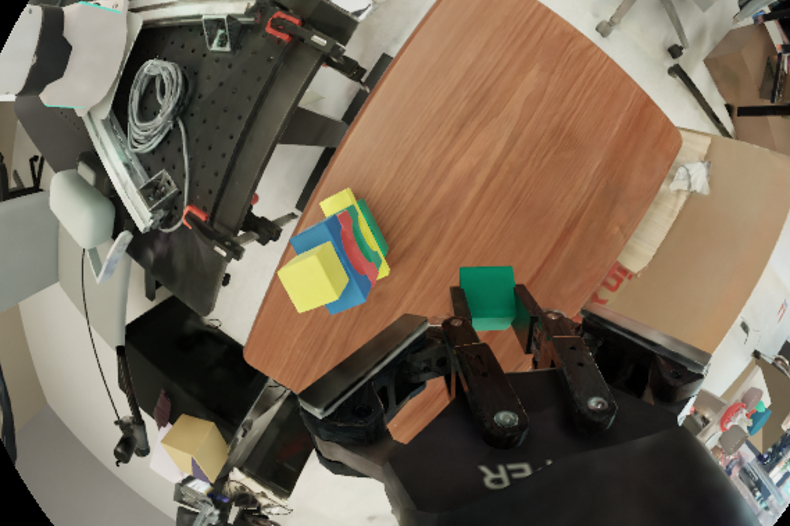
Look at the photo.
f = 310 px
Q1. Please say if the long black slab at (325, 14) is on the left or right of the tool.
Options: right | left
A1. left

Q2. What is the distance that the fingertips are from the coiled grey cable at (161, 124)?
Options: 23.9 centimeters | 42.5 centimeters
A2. 42.5 centimeters

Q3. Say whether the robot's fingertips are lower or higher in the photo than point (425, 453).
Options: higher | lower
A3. higher

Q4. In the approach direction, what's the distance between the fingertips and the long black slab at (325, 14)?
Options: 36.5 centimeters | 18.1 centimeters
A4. 18.1 centimeters

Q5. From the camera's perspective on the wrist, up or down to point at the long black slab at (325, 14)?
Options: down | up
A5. up

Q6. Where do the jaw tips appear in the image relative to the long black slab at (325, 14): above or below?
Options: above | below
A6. below

